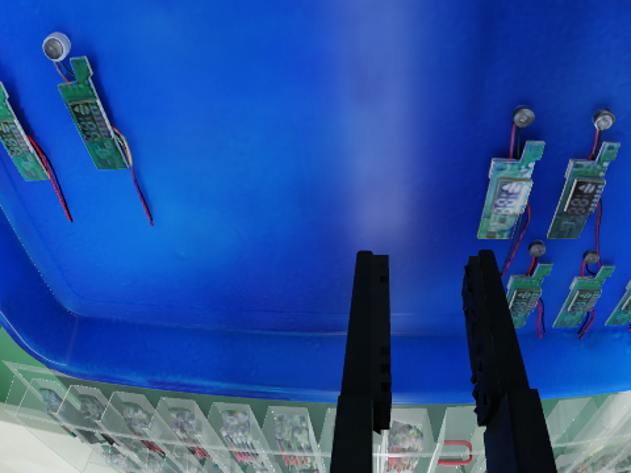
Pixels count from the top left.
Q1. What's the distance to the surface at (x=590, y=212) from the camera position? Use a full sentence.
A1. In camera coordinates, the surface at (x=590, y=212) has a depth of 142 mm.

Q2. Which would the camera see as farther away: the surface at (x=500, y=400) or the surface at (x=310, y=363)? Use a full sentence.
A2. Of the pair the surface at (x=500, y=400) and the surface at (x=310, y=363), the one farther out is the surface at (x=310, y=363).

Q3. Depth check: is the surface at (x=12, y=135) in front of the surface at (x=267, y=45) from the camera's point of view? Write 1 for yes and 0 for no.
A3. 0

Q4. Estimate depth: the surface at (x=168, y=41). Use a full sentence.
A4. From the lens, the surface at (x=168, y=41) is about 121 mm away.

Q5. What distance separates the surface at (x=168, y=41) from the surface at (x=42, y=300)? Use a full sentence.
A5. The surface at (x=42, y=300) lies at a distance from the surface at (x=168, y=41) of about 146 mm.

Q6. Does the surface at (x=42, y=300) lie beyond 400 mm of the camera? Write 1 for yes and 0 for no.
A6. 0

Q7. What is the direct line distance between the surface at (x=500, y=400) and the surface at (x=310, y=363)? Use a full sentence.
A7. The surface at (x=310, y=363) lies at a distance from the surface at (x=500, y=400) of about 124 mm.

